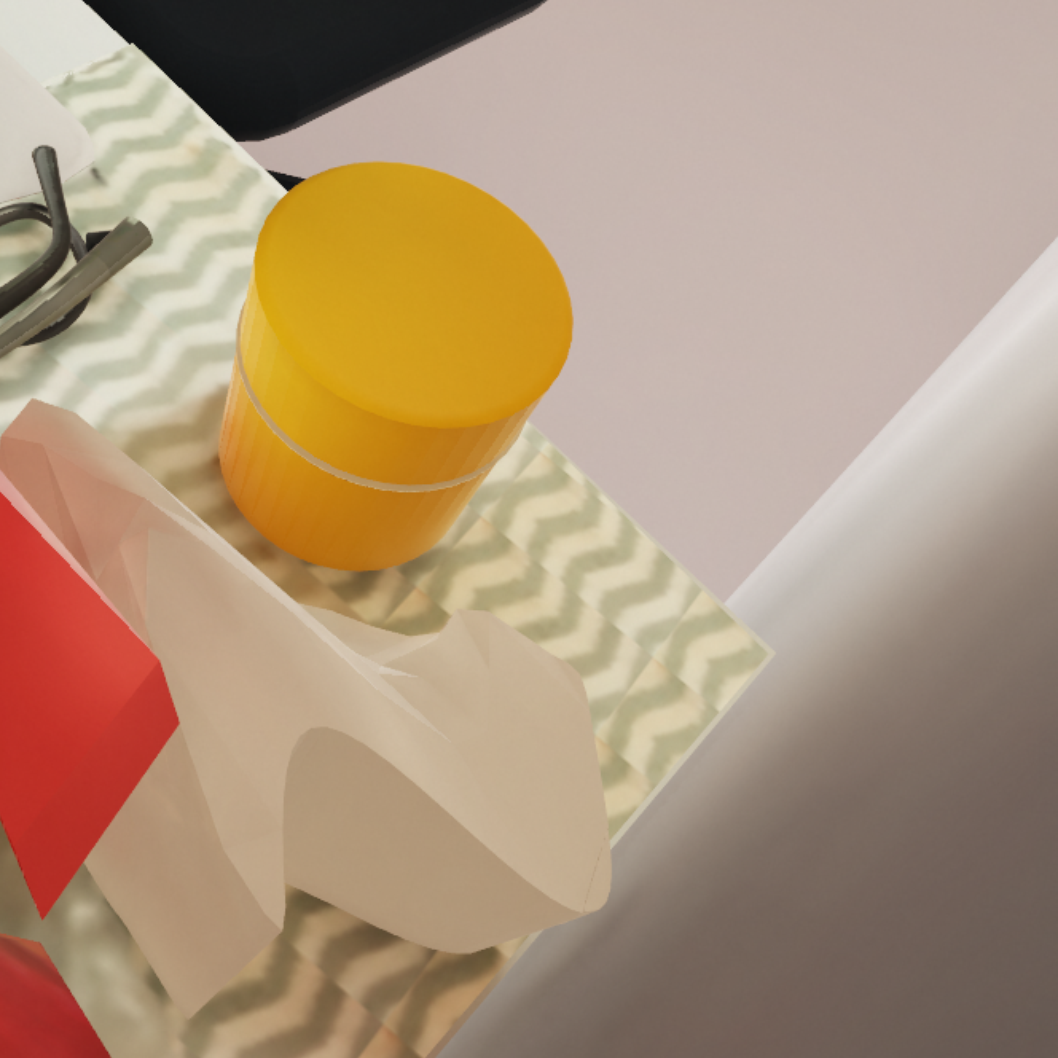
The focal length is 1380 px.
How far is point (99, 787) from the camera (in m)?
0.230
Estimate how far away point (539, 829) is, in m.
0.369
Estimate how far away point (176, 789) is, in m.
0.283
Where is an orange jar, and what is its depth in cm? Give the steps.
Pixel: (262, 474)
Edges: (220, 437), (447, 530)
Size in the image = √((447 - 220)² + (530 - 437)²) = 245 px
Physical size ≈ 8.3 cm
Depth = focal length · physical size / size in the image = 1380 · 8.3 / 245 = 46.8 cm
